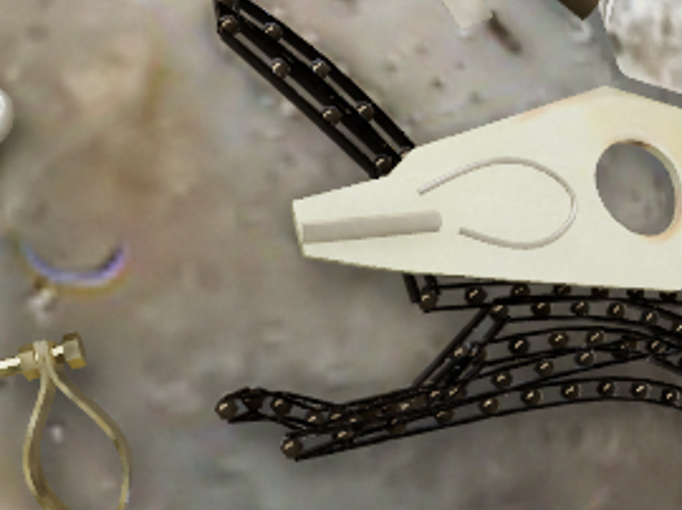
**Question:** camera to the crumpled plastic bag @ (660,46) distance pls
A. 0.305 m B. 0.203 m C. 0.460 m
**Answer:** B.

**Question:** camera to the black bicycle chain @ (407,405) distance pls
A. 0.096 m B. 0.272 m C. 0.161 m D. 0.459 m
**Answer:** C.

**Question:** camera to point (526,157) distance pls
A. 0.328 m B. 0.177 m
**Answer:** B.

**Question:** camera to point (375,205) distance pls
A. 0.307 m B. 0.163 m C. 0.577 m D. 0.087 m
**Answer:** B.

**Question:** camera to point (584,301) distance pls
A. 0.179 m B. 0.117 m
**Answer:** A.

